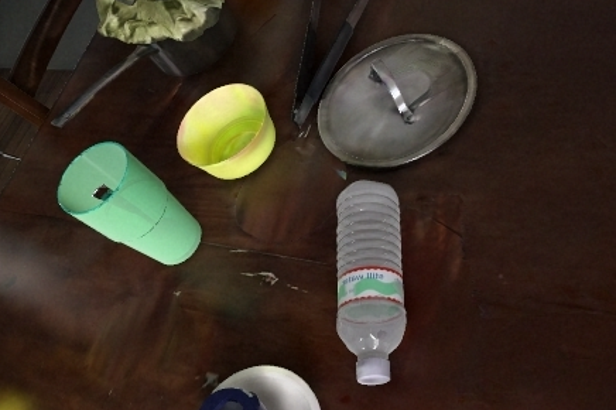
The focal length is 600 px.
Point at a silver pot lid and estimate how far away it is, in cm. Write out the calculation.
Location: (414, 82)
Edge pixels: (322, 138), (472, 63)
Size in the image = √((472 − 322)² + (138 − 63)²) = 168 px
Actual size ≈ 19.2 cm
Distance from the camera = focal length × actual size ÷ size in the image = 600 × 19.2 ÷ 168 = 68.6 cm
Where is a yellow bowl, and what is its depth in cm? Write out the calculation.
Location: (222, 149)
Edge pixels: (181, 156), (268, 113)
Size in the image = √((268 − 181)² + (156 − 113)²) = 97 px
Actual size ≈ 11.8 cm
Distance from the camera = focal length × actual size ÷ size in the image = 600 × 11.8 ÷ 97 = 73.0 cm
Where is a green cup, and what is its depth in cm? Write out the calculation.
Location: (166, 219)
Edge pixels: (73, 161), (187, 258)
Size in the image = √((187 − 73)² + (258 − 161)²) = 150 px
Actual size ≈ 15.5 cm
Distance from the camera = focal length × actual size ÷ size in the image = 600 × 15.5 ÷ 150 = 62.0 cm
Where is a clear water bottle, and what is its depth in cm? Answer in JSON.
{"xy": [377, 325], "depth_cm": 51.6}
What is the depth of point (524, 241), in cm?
56.7
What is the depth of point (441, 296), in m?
0.571
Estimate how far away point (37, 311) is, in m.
0.740
